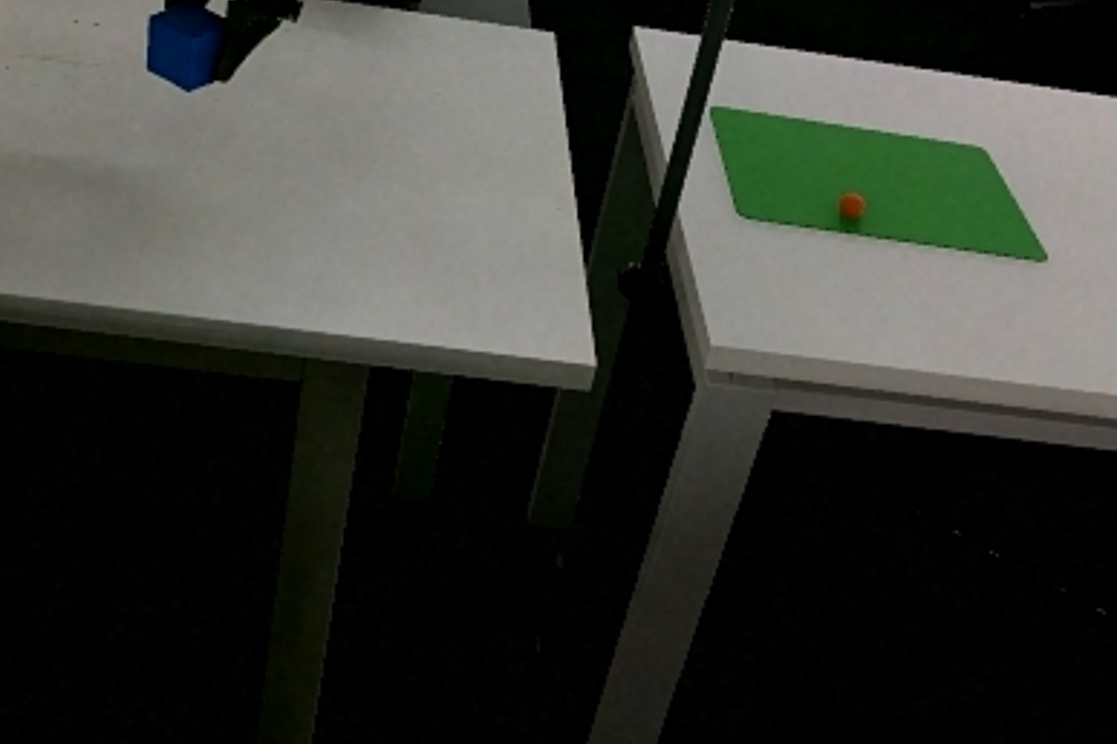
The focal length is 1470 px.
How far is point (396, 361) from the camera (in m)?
1.117
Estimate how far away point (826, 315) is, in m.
1.229
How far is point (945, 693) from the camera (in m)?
1.817
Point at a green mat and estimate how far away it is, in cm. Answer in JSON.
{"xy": [919, 194], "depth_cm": 143.5}
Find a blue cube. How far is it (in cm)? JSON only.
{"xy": [183, 47], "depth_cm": 120.6}
